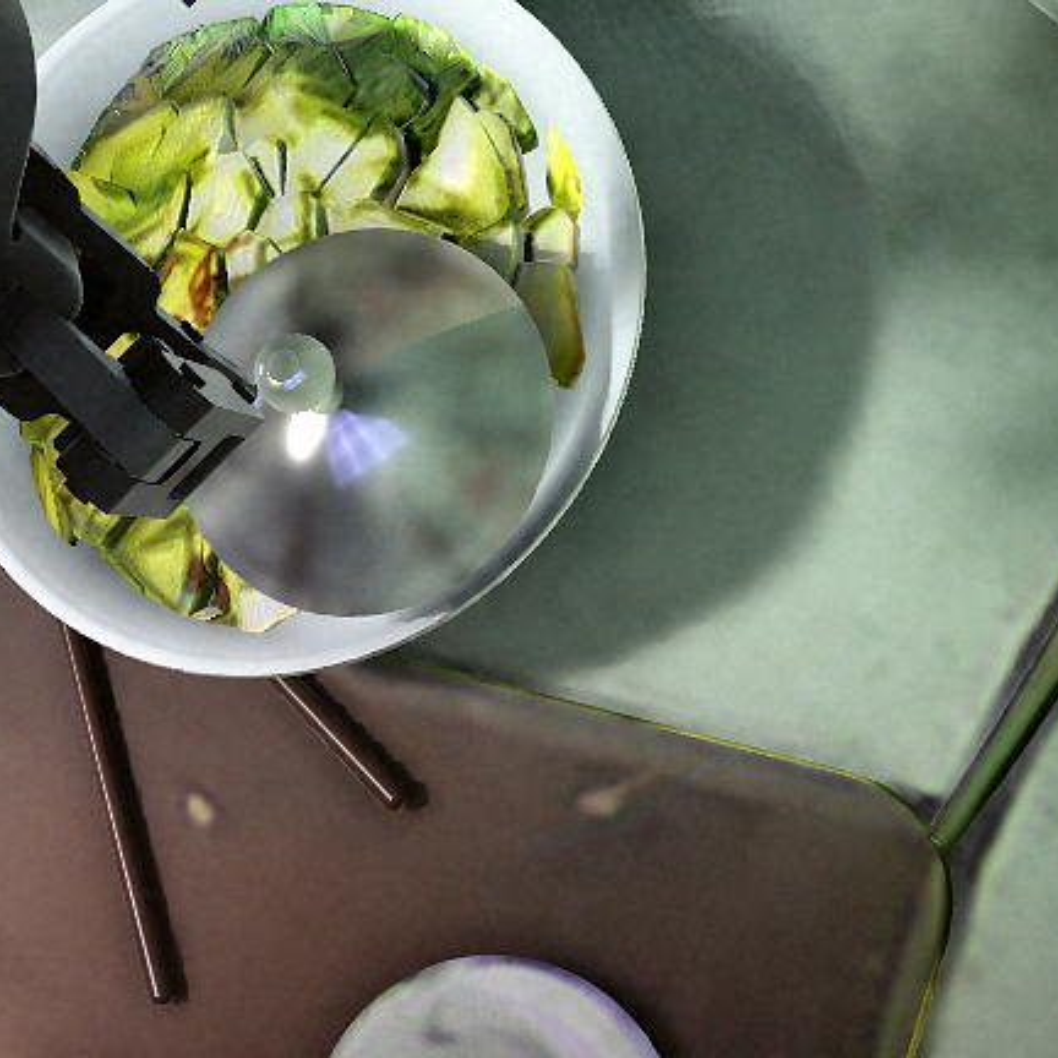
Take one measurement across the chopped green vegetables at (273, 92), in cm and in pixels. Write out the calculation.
Physical span ≈ 2.7 cm
Edges: (235, 109), (342, 63)
Apparent span = √((342 − 235)² + (109 − 63)²) = 116 px
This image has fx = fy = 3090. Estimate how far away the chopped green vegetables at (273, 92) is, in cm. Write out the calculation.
Depth = focal length × physical span / apparent span = 3090 × 2.7 / 116 = 71.9 cm
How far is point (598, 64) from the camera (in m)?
0.76
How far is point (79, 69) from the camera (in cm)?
74.0
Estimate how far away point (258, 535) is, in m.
0.67
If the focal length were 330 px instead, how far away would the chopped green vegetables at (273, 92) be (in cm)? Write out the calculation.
Depth = focal length × physical span / apparent span = 330 × 2.7 / 116 = 7.7 cm
